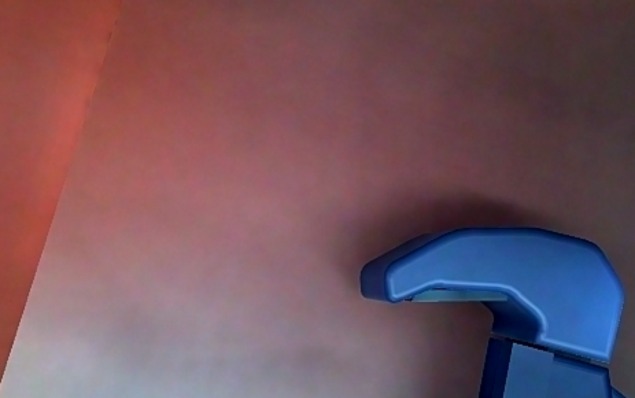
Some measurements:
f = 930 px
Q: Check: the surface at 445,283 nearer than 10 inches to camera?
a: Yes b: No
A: a
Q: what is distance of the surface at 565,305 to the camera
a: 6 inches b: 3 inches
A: a
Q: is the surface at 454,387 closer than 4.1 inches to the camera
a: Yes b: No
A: b
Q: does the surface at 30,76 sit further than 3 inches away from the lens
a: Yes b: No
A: a
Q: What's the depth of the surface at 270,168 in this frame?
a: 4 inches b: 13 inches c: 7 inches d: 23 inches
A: c
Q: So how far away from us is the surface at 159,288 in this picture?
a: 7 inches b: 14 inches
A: a
